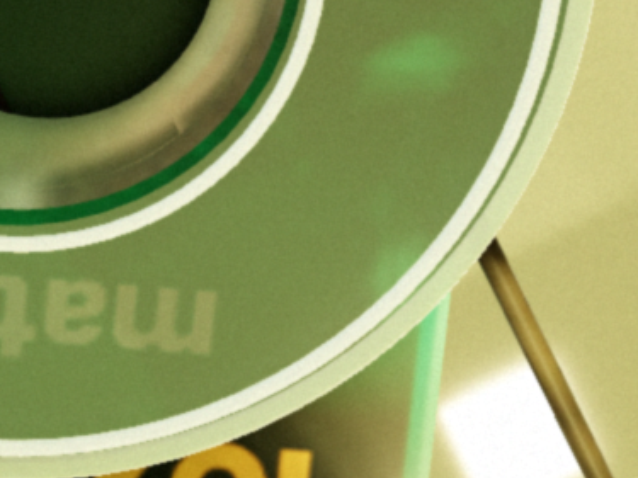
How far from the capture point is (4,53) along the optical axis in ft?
0.309

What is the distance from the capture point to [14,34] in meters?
0.094

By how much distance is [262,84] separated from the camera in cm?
7.7

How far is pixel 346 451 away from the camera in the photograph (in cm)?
10.2

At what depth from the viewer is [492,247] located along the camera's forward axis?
10.0 centimetres

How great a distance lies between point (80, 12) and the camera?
9.5 cm

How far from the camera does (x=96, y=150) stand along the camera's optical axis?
85mm

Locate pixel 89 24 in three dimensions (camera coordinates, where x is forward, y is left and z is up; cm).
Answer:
(9.5, 1.6, 1.5)

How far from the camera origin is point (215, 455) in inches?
3.97

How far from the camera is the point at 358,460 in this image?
102 mm
